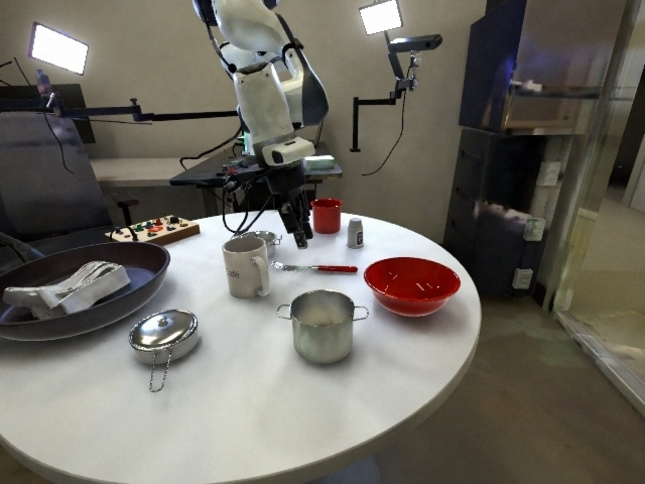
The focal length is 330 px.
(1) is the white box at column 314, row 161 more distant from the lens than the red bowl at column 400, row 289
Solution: Yep.
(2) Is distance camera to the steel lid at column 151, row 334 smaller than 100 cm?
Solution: Yep.
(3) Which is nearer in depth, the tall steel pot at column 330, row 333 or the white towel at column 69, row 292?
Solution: tall steel pot
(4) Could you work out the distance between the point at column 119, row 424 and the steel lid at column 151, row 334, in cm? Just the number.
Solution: 12.6
